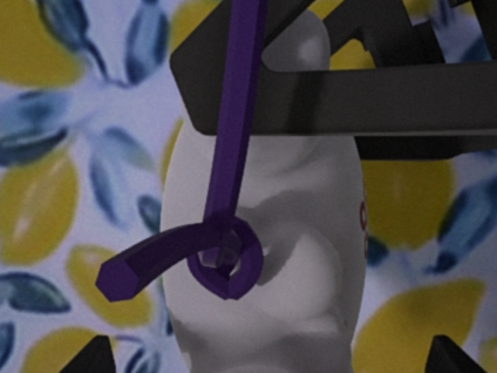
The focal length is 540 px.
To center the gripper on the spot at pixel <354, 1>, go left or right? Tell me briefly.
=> To line up with the spot at pixel <354, 1>, the gripper must shift right.
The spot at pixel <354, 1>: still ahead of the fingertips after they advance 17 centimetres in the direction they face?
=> no
